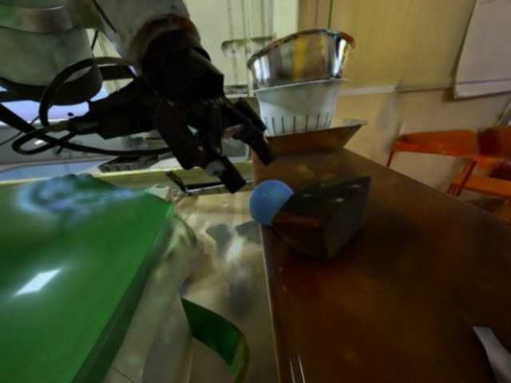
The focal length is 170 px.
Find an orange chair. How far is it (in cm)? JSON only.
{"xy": [453, 144], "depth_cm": 129.0}
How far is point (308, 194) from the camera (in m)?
0.177
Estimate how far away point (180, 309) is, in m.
0.140
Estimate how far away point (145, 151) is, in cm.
28.9
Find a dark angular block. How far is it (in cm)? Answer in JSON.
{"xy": [344, 199], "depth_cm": 14.5}
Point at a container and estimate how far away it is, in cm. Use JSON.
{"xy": [169, 282], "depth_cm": 8.3}
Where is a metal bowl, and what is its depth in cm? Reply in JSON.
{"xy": [269, 68], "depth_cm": 38.2}
